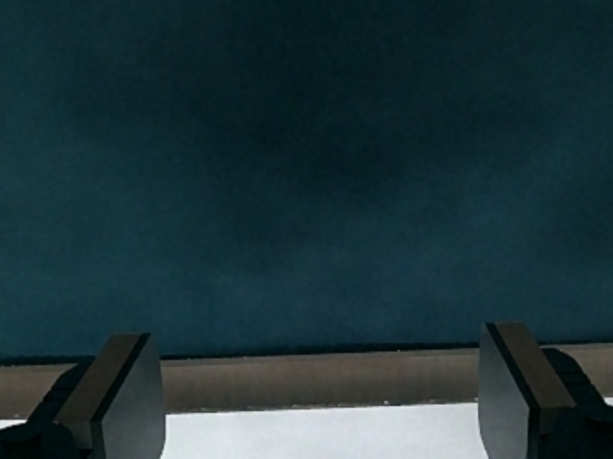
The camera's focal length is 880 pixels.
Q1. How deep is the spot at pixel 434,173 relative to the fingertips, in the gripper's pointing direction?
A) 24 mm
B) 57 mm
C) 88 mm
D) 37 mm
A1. A) 24 mm

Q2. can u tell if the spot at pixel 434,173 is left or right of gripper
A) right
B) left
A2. A) right

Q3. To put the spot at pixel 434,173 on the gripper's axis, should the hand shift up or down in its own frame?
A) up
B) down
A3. A) up

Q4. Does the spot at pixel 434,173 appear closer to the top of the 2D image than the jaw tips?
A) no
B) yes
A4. B) yes

